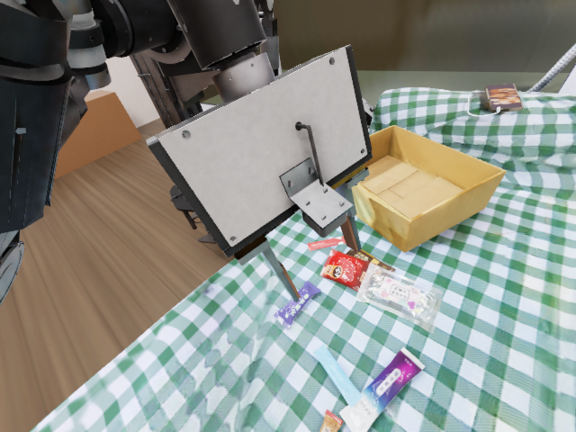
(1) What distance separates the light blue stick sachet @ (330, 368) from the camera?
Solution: The light blue stick sachet @ (330, 368) sits about 16.3 in away.
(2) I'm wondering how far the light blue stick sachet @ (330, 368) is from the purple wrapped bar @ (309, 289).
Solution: 5.9 in
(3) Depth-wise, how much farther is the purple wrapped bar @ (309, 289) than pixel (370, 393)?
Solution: That's about 5.6 in.
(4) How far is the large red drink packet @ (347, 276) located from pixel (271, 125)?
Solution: About 17.6 in apart.
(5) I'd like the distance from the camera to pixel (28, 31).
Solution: Pixel (28, 31) sits about 4.0 in away.
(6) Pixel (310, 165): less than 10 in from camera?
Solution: Yes.
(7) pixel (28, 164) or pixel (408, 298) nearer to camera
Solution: Looks like pixel (28, 164).
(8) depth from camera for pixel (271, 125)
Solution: 5.8 in from the camera.
